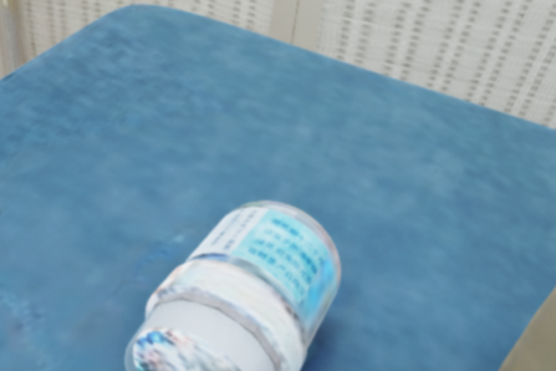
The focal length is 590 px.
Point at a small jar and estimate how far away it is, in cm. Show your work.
Position in the image: (255, 233)
Edge pixels: (221, 220), (333, 299)
Size in the image = √((333 − 221)² + (299 − 220)²) = 137 px
Actual size ≈ 6.2 cm
Distance = focal length × actual size ÷ size in the image = 590 × 6.2 ÷ 137 = 26.7 cm
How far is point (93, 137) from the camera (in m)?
0.389
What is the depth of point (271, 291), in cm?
22.9
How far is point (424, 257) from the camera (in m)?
0.363
